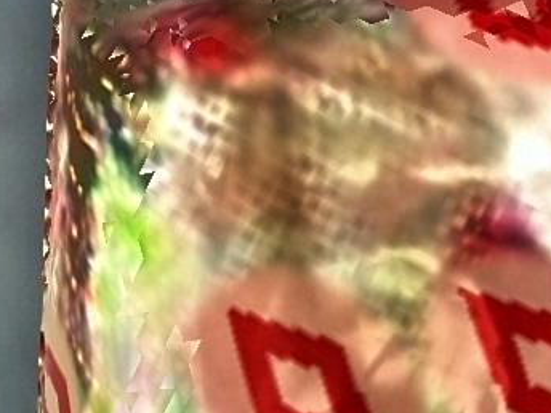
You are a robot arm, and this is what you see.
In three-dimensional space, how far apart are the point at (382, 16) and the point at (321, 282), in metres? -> 0.027
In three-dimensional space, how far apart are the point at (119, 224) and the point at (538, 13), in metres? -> 0.044
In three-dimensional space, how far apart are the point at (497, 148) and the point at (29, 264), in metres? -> 0.065
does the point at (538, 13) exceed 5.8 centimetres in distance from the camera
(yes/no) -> Yes.
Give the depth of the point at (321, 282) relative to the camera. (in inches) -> 4.6
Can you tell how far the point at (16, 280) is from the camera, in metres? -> 0.160
